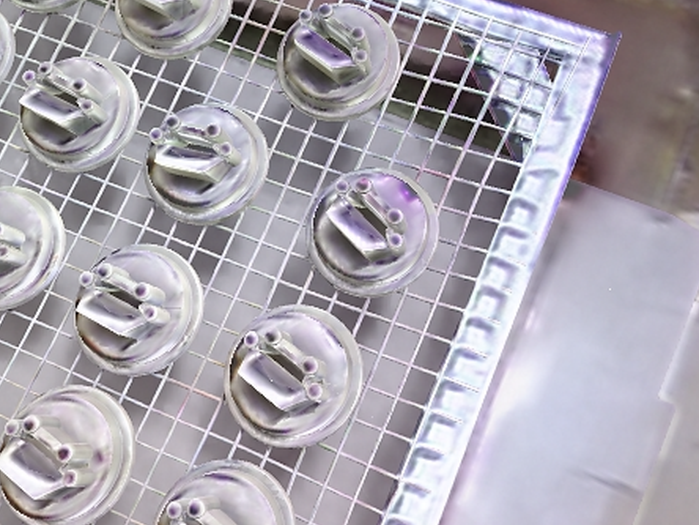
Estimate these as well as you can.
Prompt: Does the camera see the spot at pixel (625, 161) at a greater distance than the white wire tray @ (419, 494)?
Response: yes

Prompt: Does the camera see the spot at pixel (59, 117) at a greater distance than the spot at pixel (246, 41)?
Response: no

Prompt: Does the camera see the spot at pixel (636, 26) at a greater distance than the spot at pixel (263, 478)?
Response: yes

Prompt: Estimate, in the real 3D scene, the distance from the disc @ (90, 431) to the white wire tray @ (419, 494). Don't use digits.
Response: six inches

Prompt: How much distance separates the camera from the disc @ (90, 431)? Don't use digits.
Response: twelve inches

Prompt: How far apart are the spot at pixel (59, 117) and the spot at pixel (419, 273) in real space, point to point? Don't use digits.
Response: eight inches

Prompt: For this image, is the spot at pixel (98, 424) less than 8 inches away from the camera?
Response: no

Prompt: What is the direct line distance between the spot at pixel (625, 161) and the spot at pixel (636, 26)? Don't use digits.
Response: four inches

